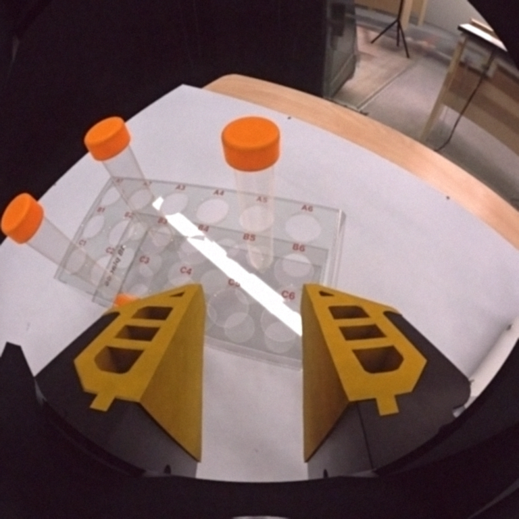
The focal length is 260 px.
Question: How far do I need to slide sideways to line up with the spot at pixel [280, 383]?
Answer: 0.7 inches right.

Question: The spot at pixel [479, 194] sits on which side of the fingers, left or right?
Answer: Right.

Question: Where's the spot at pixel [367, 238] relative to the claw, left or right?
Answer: Right.

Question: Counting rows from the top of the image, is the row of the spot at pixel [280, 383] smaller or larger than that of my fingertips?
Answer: Larger.

